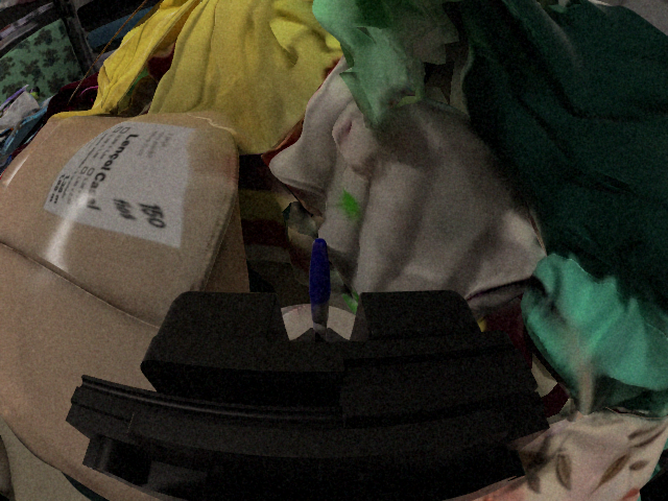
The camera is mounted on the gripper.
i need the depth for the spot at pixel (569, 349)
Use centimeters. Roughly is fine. Approximately 11 centimeters.
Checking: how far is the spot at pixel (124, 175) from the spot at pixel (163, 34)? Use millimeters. About 155 millimeters, straight-line.
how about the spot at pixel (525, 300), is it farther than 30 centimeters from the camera nope
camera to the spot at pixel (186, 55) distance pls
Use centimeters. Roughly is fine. The camera is 19 centimeters from the spot at pixel (186, 55).
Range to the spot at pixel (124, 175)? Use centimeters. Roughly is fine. Depth: 16 centimeters.
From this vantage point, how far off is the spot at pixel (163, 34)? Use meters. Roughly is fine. It's about 0.19 meters away.
